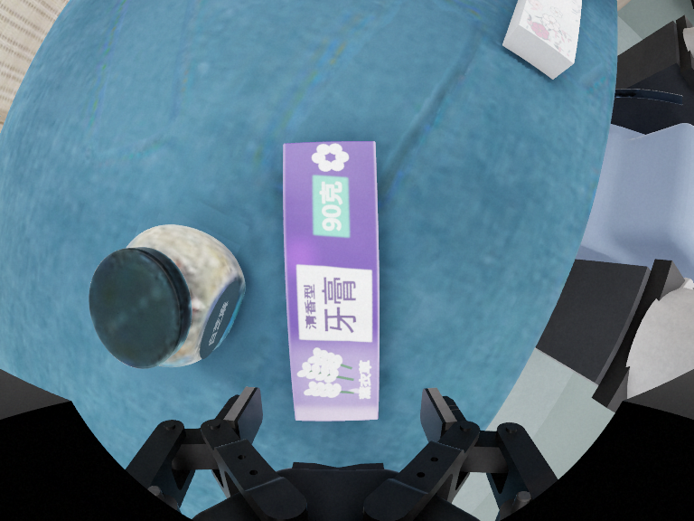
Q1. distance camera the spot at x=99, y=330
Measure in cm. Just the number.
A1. 13.7

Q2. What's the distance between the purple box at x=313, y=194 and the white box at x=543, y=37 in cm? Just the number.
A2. 23.7

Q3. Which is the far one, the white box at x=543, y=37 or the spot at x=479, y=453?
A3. white box at x=543, y=37

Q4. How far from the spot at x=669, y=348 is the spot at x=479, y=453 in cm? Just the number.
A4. 25.5

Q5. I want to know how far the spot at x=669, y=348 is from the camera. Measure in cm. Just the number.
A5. 16.8

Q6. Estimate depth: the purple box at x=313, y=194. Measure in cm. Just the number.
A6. 18.7

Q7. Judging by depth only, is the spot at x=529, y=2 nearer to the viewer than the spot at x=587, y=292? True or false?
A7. true

